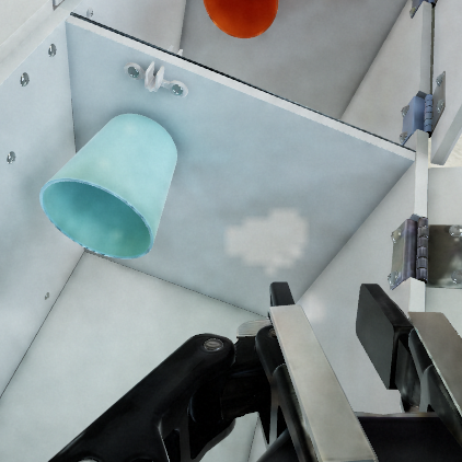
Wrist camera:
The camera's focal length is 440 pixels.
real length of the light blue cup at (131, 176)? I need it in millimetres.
102 millimetres
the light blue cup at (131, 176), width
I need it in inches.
2.7 inches
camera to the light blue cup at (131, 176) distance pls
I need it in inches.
10.8 inches
